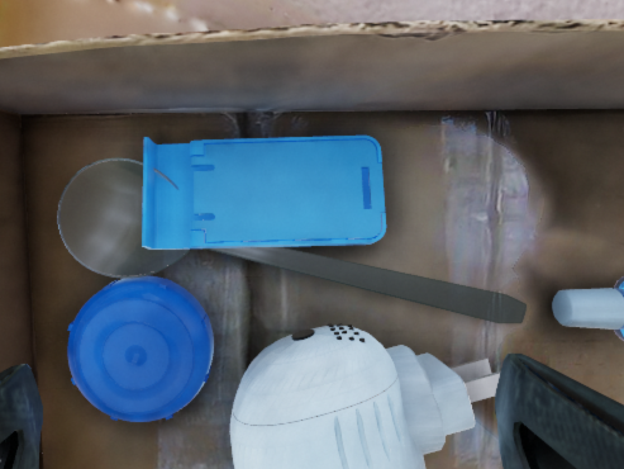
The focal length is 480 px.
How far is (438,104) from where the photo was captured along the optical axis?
0.541 ft

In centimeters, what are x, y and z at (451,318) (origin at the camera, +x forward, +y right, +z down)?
(18.1, 4.9, 3.0)

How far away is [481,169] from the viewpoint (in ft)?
0.577

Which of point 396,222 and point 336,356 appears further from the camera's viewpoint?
point 396,222

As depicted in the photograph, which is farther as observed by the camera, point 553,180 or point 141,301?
point 553,180

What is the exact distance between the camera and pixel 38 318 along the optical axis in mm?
166

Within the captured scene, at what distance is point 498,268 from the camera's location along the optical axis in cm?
18.0

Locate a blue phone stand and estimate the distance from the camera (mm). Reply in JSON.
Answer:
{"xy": [280, 173], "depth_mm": 161}

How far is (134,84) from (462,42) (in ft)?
0.273

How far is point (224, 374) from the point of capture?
175 millimetres

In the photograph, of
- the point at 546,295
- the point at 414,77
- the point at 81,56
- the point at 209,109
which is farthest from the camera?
the point at 546,295

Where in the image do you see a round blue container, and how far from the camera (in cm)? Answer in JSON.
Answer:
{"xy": [114, 356], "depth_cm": 15.6}

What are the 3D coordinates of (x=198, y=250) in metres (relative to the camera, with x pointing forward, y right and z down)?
(0.169, -0.041, 0.006)

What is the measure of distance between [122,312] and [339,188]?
0.083 m

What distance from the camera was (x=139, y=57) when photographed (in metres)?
0.107

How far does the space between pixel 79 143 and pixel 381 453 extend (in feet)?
0.450

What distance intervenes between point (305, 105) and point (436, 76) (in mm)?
43

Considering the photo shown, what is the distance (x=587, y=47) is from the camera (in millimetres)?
120

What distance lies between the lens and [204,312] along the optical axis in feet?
0.553
